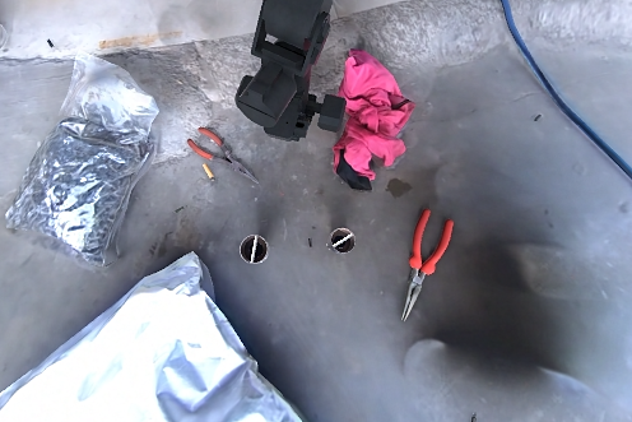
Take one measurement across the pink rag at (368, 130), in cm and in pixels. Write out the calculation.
True size ≈ 24.2 cm
Edge pixels: (355, 189), (383, 67)
Size in pixels = √((383 - 355)² + (189 - 67)²) = 125 px
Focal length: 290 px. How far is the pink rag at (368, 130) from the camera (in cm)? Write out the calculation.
Distance from the camera = focal length × true size / size in pixels = 290 × 24.2 / 125 = 56.1 cm
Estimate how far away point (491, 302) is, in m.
0.498
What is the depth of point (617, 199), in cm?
55.0
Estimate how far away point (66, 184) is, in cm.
45.4
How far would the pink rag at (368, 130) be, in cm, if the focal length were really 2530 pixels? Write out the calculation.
Distance from the camera = focal length × true size / size in pixels = 2530 × 24.2 / 125 = 489.8 cm
